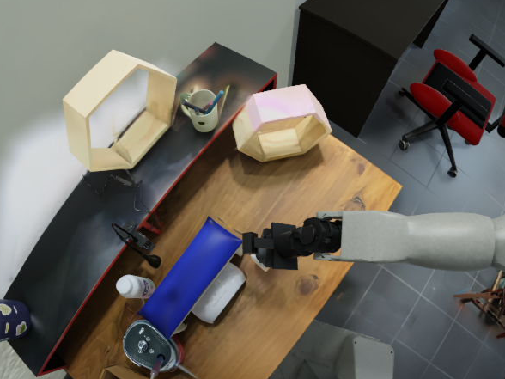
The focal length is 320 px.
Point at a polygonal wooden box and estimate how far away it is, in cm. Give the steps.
Position in the image: (285, 144)
Opposite edges: (233, 133), (325, 114)
Size in the image = √((325 - 233)² + (133 - 114)²) = 94 px
Real size ≈ 26.0 cm
Distance = focal length · real size / size in the image = 320 · 26.0 / 94 = 88.5 cm
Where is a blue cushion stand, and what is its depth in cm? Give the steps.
Position in the image: (186, 290)
Opposite edges: (156, 328), (228, 231)
Size in the image = √((228 - 156)² + (328 - 231)²) = 121 px
Real size ≈ 30.5 cm
Distance = focal length · real size / size in the image = 320 · 30.5 / 121 = 80.7 cm
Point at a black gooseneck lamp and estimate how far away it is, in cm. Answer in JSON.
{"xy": [155, 264], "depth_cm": 60.1}
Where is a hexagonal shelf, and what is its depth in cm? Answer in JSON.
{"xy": [111, 68], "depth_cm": 56.5}
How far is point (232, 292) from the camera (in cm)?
83.8
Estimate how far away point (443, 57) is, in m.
1.457
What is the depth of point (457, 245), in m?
0.451
